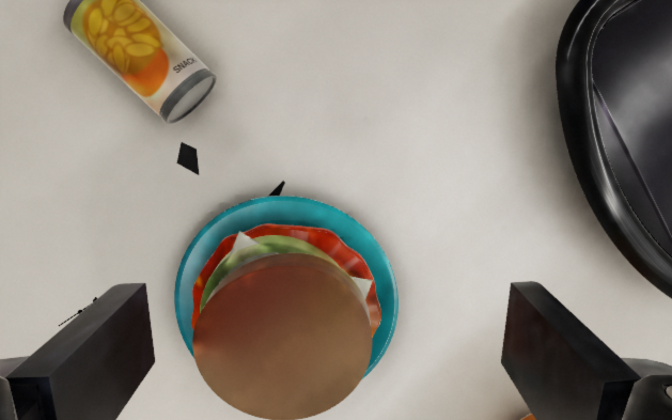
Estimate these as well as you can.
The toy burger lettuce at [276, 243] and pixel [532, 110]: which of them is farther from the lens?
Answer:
Pixel [532, 110] is the more distant one.
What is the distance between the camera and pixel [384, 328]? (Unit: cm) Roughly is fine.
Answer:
About 21 centimeters.
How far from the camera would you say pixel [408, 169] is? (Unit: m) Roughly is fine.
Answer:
Roughly 0.21 meters from the viewpoint.
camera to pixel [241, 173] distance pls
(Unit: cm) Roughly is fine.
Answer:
It's about 20 centimeters away.
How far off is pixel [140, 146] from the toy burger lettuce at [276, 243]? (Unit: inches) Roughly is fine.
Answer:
The distance is about 3 inches.
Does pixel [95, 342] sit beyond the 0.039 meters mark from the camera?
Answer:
yes
